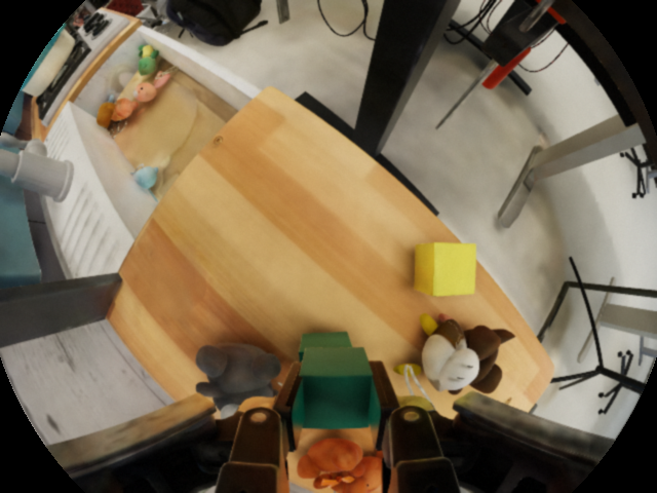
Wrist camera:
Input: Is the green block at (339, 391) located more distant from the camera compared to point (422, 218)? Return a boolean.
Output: False
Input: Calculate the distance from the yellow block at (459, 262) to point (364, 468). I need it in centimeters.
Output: 16.0 cm
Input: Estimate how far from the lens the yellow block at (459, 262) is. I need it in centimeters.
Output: 11.9 cm
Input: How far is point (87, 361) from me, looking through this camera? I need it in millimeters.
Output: 97 mm
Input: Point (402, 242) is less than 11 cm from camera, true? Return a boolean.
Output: False
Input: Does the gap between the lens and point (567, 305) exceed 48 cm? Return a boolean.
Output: True
